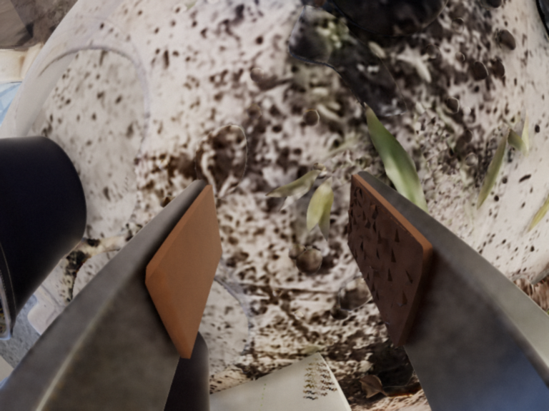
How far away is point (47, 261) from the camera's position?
0.330ft

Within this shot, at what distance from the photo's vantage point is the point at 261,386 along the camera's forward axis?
17.7 cm

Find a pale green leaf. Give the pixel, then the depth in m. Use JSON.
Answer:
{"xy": [323, 208], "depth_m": 0.131}

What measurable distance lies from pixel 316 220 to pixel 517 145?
0.134m

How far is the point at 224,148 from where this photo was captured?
4.78 inches

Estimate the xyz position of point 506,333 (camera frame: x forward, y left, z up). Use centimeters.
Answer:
(2.1, -2.7, -1.5)

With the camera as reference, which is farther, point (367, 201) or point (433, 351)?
point (367, 201)

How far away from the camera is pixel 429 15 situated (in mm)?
91

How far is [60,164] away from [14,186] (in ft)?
0.129

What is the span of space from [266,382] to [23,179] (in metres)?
0.203

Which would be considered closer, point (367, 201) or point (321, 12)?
point (367, 201)

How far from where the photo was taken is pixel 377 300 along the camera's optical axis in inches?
2.41

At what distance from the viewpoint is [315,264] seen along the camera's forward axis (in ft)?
0.460

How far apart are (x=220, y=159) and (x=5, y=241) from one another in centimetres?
10.4

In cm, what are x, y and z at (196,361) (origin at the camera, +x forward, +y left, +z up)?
(14.1, 4.7, -9.4)

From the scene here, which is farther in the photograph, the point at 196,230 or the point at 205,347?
the point at 205,347

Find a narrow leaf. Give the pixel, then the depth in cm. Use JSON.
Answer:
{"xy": [514, 138], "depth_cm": 11.4}

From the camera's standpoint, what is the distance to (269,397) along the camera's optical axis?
16.2cm

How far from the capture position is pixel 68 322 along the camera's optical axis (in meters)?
0.025
